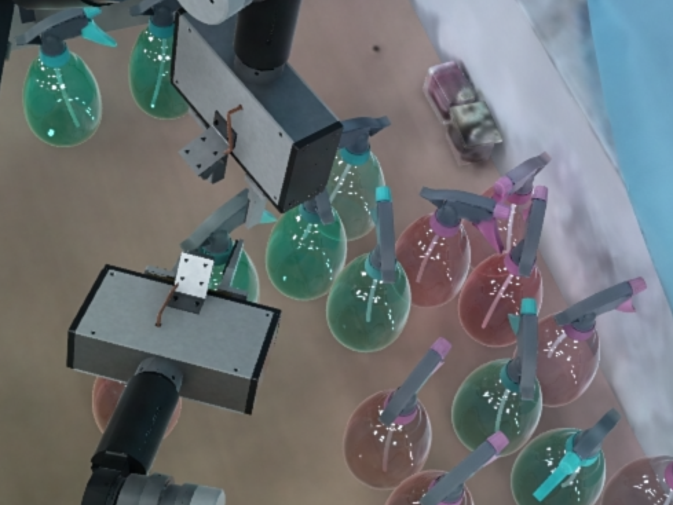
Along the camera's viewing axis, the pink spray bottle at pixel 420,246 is 4 feet out.
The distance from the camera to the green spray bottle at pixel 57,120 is 4 feet.
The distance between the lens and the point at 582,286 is 4 feet.
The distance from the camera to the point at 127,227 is 4 feet.
